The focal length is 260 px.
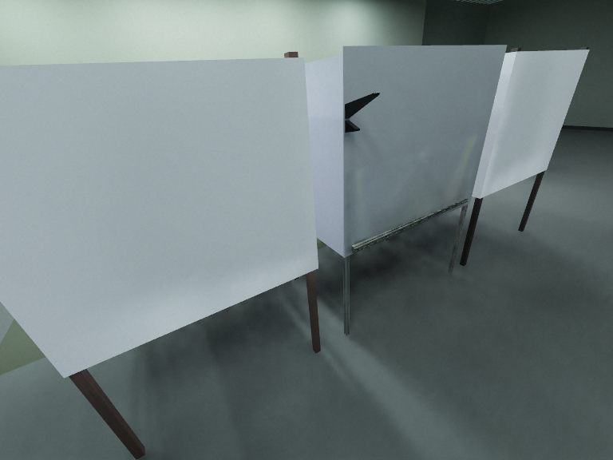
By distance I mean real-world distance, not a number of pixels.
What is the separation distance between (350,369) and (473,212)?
1.647 m

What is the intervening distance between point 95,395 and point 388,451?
134.7 centimetres

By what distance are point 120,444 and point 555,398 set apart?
7.713ft

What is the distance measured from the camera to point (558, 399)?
1.424 m

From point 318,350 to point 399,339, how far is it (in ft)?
1.870

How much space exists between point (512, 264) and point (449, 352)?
131.1 centimetres

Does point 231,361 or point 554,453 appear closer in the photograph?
point 554,453

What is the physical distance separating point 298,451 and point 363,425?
0.359 meters

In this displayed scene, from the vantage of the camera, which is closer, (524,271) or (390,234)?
(390,234)

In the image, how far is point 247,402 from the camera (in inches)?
60.40

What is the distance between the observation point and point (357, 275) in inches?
97.93

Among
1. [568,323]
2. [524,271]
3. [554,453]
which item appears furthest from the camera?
[524,271]

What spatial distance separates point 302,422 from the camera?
1424 mm

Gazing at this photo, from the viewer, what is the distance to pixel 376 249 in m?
2.845

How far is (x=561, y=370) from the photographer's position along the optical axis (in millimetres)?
1557

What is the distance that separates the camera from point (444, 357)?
168.9cm

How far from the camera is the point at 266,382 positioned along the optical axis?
1631 mm

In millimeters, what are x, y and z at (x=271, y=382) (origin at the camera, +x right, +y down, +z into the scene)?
(-215, 947, 1628)

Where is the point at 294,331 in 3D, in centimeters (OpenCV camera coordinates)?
(-9.3, 75.5, 196.6)

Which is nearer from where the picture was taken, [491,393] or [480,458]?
[480,458]

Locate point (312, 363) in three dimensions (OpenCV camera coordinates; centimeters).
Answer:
(3.9, 87.5, 172.1)

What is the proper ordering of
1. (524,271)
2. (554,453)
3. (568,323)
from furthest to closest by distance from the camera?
(524,271) > (568,323) > (554,453)

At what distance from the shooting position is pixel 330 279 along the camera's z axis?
2465 mm
